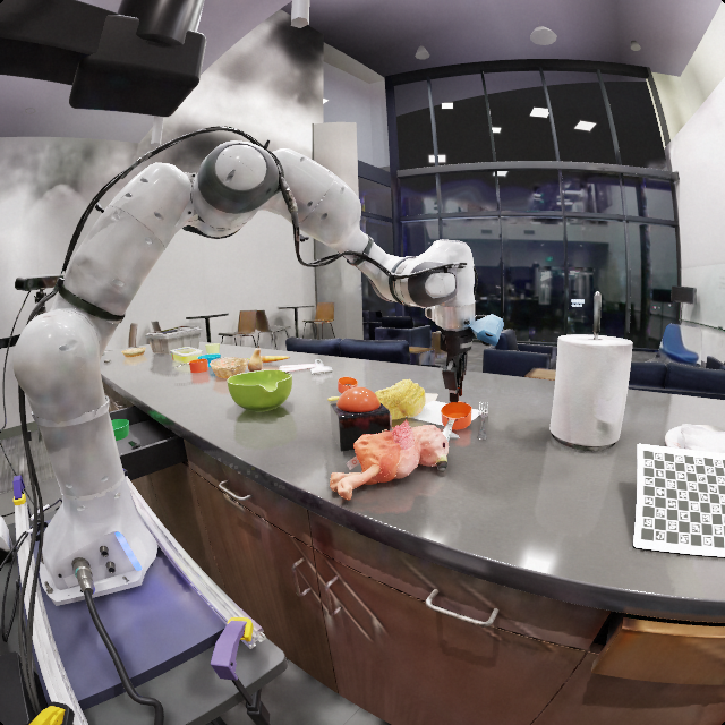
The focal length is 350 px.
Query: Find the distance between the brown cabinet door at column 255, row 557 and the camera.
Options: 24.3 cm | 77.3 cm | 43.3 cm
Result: 77.3 cm
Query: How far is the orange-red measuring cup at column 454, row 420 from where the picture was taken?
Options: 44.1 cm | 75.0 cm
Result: 75.0 cm
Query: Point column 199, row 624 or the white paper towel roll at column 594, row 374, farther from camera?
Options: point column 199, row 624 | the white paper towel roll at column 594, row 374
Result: the white paper towel roll at column 594, row 374
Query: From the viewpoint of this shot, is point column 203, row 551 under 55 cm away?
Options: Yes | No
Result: No
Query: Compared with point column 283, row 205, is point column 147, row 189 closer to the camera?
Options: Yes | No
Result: Yes
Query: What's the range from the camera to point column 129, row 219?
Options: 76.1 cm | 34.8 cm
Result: 34.8 cm
